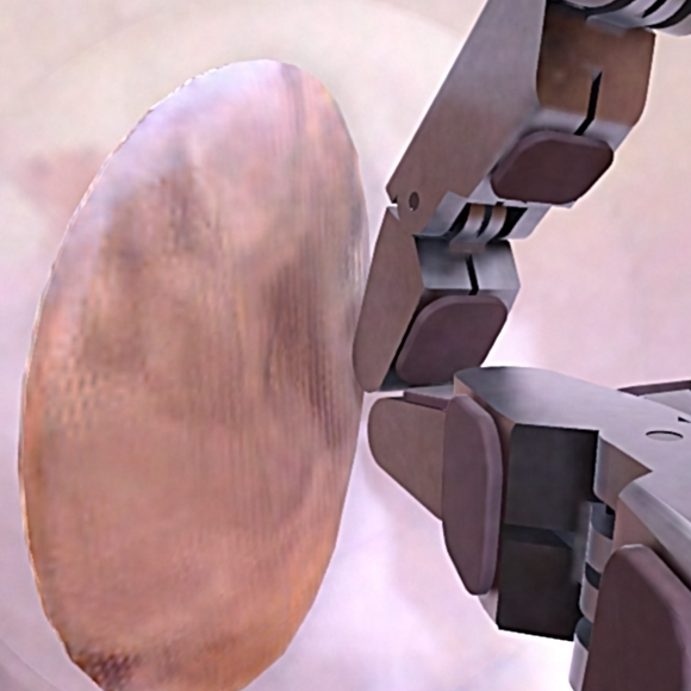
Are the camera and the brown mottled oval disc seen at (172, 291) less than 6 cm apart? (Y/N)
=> N
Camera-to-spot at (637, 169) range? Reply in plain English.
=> The spot at (637, 169) appears at a camera distance of 22.5 cm.
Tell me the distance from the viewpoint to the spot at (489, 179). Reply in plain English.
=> Relative to the camera, the spot at (489, 179) sits at a depth of 16.6 cm.
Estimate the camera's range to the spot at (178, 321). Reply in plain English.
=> The spot at (178, 321) is at a depth of 15.4 cm.
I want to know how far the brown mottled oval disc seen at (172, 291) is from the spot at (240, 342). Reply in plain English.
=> The Euclidean distance from the brown mottled oval disc seen at (172, 291) to the spot at (240, 342) measures 2.6 cm.
